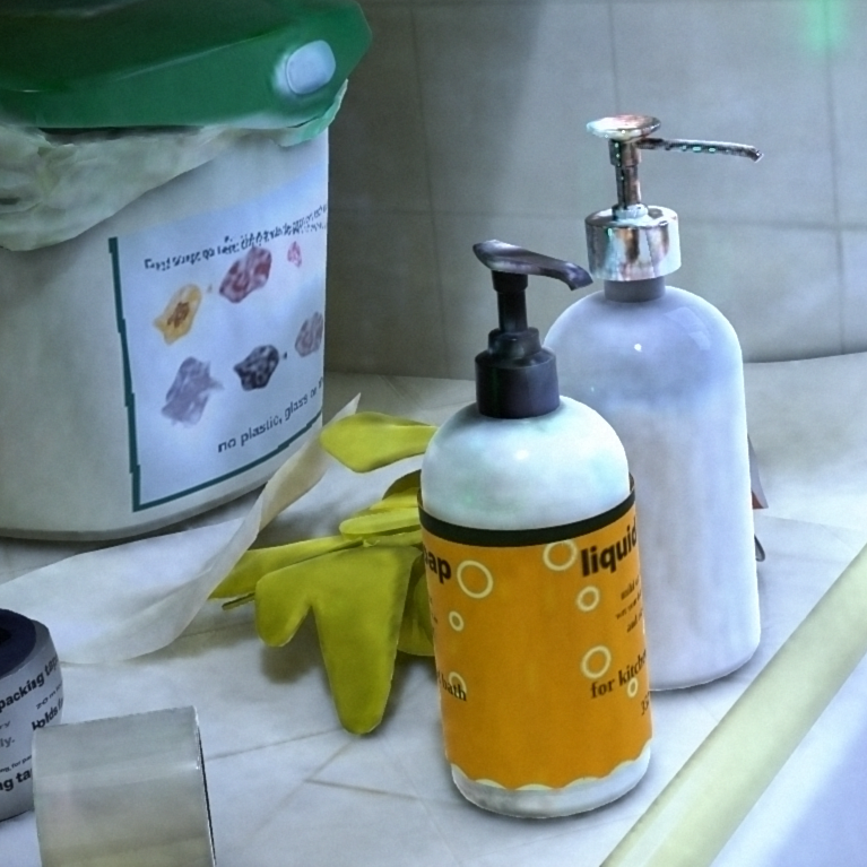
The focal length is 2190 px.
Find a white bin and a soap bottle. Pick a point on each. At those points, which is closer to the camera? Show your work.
White bin: at (95, 239), depth ≈ 90.7 cm
Soap bottle: at (497, 568), depth ≈ 67.4 cm
Compare the depths: 67.4 < 90.7
Closer: soap bottle
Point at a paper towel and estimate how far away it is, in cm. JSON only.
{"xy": [102, 624], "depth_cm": 88.1}
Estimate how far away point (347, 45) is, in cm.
100.4
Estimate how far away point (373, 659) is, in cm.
77.8
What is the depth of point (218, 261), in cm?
95.3
